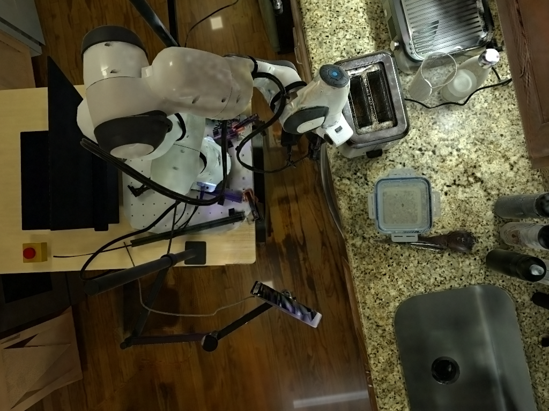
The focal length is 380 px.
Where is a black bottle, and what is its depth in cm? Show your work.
Pixel: (493, 260)
Opposite edges: (504, 274), (509, 251)
Size in pixels = sqrt((509 - 504)^2 + (274 - 251)^2) = 24 px
Real size ≈ 7.1 cm
Depth = focal length * real size / size in pixels = 380 * 7.1 / 24 = 112.4 cm
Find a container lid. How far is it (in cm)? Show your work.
Pixel: (420, 195)
Opposite edges: (373, 185), (432, 224)
Size in pixels = sqrt((432 - 373)^2 + (224 - 185)^2) = 71 px
Real size ≈ 21.2 cm
Depth = focal length * real size / size in pixels = 380 * 21.2 / 71 = 113.5 cm
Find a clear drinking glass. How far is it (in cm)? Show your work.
Pixel: (432, 65)
Opposite edges: (421, 63), (440, 88)
Size in pixels = sqrt((440 - 421)^2 + (88 - 63)^2) = 31 px
Real size ≈ 9.3 cm
Depth = focal length * real size / size in pixels = 380 * 9.3 / 31 = 114.0 cm
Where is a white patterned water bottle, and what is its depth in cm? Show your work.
Pixel: (527, 240)
Opposite edges: (523, 247), (525, 222)
Size in pixels = sqrt((525 - 523)^2 + (247 - 222)^2) = 25 px
Real size ≈ 7.0 cm
Depth = focal length * real size / size in pixels = 380 * 7.0 / 25 = 106.4 cm
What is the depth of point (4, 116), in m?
1.389
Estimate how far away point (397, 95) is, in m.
1.033
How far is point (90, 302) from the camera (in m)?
2.267
